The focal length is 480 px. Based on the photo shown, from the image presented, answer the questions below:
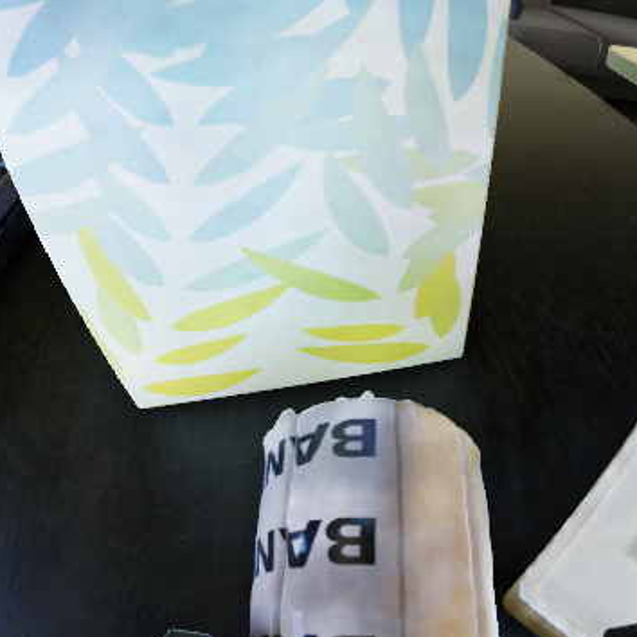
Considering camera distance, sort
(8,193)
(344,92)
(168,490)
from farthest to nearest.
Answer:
(8,193) > (168,490) > (344,92)

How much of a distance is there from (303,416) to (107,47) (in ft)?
0.27

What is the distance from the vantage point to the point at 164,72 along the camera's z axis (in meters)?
0.08

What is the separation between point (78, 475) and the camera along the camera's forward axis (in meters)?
0.14

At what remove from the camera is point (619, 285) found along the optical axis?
6.74 inches

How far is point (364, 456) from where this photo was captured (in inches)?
3.14

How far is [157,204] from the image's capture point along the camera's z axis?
0.341 feet

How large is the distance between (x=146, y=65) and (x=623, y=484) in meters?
0.15

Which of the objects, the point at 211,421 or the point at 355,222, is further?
the point at 211,421

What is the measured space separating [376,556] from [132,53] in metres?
0.10

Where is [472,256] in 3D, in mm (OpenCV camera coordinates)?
(41, -17, 125)

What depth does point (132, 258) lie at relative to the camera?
11.3cm

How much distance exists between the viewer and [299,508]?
0.08 meters

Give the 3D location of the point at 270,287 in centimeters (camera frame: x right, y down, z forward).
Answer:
(-1.2, -0.8, 12.5)

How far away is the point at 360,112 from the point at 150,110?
1.70 inches

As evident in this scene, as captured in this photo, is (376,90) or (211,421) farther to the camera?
(211,421)

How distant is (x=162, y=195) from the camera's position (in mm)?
102
